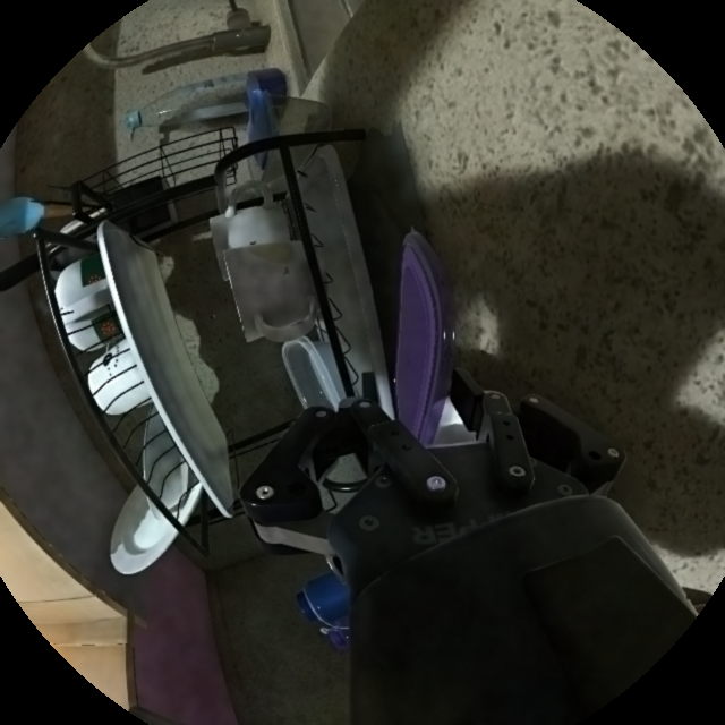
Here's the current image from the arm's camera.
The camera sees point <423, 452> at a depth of 8.5 cm.
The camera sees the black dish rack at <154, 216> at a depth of 30.4 cm.
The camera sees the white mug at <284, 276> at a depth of 26.5 cm.
